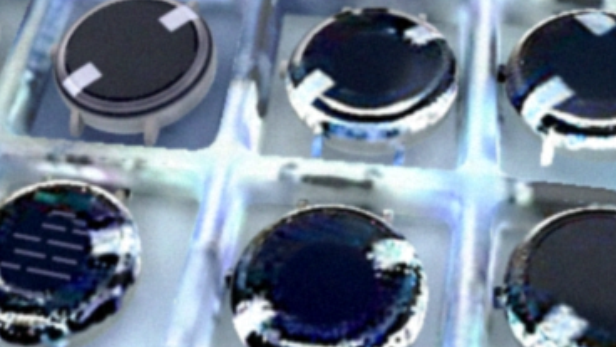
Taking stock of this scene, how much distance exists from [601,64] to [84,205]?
134mm

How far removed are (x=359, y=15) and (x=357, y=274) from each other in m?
0.08

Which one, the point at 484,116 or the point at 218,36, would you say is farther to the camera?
the point at 218,36

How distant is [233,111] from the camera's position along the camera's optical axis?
24.7 centimetres

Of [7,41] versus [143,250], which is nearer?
[143,250]

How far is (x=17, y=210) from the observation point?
23.1 cm

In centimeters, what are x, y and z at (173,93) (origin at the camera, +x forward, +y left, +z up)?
(24.9, 3.6, 2.1)

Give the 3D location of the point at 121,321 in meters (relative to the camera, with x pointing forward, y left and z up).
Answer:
(0.227, 0.045, -0.035)

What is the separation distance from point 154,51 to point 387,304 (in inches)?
3.82

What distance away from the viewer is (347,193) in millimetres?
236

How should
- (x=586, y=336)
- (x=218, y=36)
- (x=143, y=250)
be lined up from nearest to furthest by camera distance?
(x=586, y=336) < (x=143, y=250) < (x=218, y=36)

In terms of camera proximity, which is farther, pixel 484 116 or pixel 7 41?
pixel 7 41

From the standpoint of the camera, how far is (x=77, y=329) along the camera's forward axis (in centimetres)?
21.4

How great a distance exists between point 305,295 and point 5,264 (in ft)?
0.24

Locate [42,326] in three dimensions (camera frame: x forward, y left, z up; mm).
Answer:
(214, 60, -35)

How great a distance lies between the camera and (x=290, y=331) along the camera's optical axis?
0.21 m

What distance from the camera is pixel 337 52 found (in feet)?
0.83

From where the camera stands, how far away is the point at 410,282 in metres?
0.21

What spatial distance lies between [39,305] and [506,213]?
0.11 m

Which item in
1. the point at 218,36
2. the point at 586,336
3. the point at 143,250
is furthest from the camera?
the point at 218,36

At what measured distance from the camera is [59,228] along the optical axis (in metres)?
0.23

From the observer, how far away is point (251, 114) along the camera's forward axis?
250mm

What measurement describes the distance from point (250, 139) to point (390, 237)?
1.95 inches
